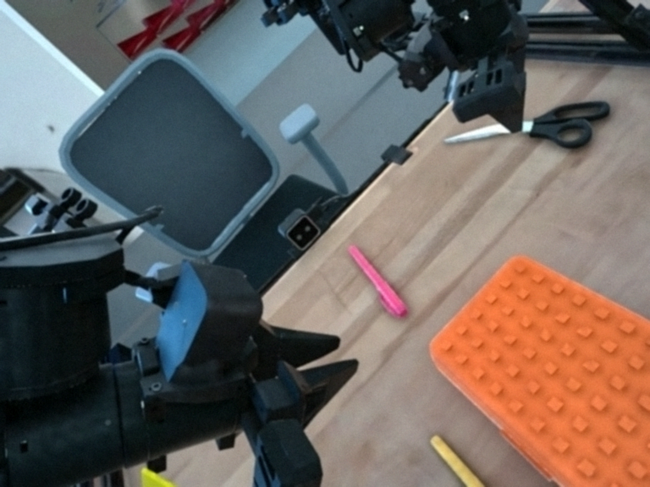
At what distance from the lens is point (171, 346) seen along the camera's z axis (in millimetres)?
213

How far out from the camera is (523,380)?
29.1 cm

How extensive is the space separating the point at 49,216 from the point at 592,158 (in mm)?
776

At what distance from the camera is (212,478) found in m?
0.465

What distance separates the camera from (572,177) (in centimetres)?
43.7

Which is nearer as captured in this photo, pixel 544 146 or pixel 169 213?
pixel 544 146

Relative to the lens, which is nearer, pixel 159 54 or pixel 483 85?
pixel 483 85

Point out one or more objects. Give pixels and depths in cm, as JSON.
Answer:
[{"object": "pink highlighter", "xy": [395, 302], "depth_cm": 45.1}, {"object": "yellow highlighter", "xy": [453, 462], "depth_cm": 33.3}, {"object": "black handled scissors", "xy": [555, 128], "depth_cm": 47.5}]

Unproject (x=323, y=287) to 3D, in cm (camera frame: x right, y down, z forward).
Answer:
(-0.2, 6.0, 54.5)

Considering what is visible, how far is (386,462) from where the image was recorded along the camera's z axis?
37.1 cm

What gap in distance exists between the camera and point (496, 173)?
0.496 metres

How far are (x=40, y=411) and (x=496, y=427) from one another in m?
0.330

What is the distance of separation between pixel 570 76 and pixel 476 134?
13.6 cm

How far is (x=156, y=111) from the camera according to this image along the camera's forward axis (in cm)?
119.3

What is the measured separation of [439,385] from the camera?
1.264 ft

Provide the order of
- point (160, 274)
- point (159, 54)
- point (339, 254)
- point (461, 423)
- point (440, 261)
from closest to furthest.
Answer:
point (160, 274)
point (461, 423)
point (440, 261)
point (339, 254)
point (159, 54)

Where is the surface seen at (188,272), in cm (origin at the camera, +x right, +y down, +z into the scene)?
(-7.5, 1.6, 21.7)

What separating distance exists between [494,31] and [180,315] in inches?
13.95
